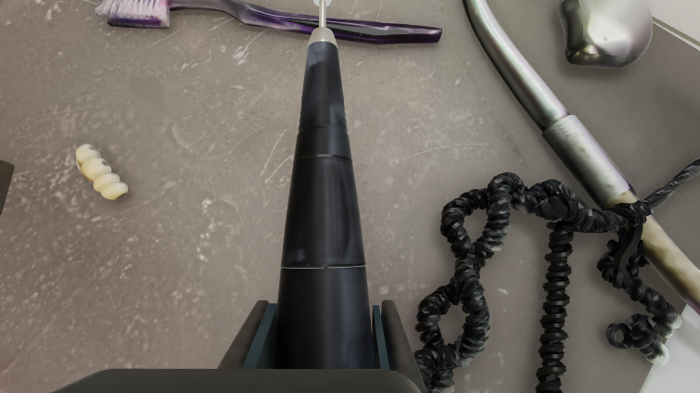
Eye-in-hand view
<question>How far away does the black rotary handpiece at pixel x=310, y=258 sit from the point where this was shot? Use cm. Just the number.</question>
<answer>9.0</answer>
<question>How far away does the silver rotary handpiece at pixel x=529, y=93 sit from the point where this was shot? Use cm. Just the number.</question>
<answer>17.5</answer>
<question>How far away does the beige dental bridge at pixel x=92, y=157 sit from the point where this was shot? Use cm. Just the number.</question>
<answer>16.9</answer>
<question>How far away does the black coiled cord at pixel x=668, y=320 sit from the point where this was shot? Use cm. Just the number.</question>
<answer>15.0</answer>
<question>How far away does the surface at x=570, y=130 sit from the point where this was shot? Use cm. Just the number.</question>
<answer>16.7</answer>
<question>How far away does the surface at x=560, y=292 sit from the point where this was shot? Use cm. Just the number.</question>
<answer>15.2</answer>
